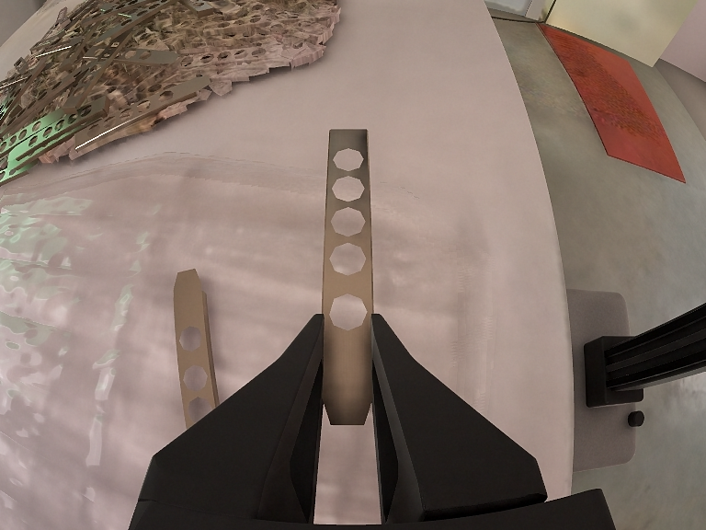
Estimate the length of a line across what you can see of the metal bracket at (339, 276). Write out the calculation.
Actual size ≈ 1.7 cm
Opposite edges: (322, 276), (372, 276)
Size in pixels = 372 - 322 = 50 px
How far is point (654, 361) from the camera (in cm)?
49.8
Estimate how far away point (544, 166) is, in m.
1.216
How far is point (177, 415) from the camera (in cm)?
14.8
